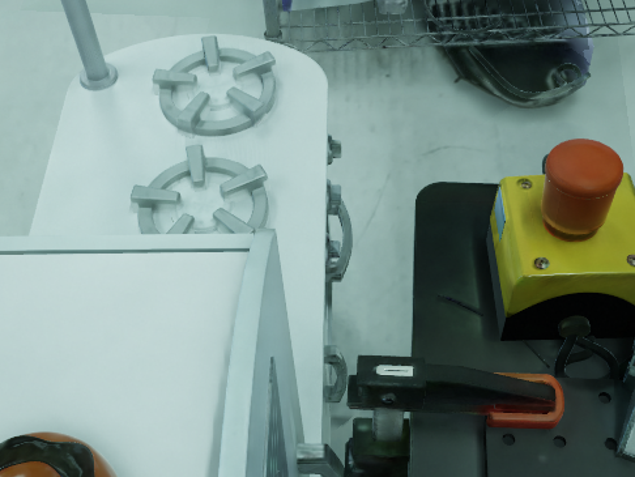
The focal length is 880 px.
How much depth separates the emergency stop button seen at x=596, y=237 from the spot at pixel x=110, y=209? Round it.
44 cm
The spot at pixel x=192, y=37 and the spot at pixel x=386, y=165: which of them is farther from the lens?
The spot at pixel x=386, y=165
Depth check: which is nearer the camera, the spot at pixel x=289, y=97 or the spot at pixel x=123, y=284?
The spot at pixel x=123, y=284
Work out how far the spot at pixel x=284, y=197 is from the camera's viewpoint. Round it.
90 cm
